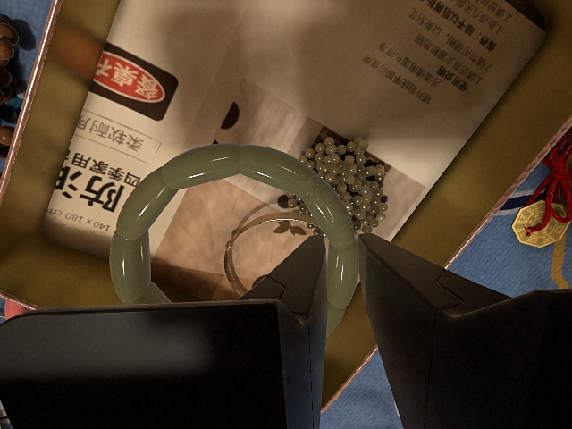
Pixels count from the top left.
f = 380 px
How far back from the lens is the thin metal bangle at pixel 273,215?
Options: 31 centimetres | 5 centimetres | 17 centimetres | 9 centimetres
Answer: 17 centimetres
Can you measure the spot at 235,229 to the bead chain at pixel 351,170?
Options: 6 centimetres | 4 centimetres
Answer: 6 centimetres
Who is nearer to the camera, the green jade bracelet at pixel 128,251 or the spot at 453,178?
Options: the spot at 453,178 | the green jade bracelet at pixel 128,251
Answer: the green jade bracelet at pixel 128,251
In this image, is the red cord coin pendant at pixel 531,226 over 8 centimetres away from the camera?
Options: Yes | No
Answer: Yes
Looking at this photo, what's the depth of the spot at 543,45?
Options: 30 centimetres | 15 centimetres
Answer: 15 centimetres
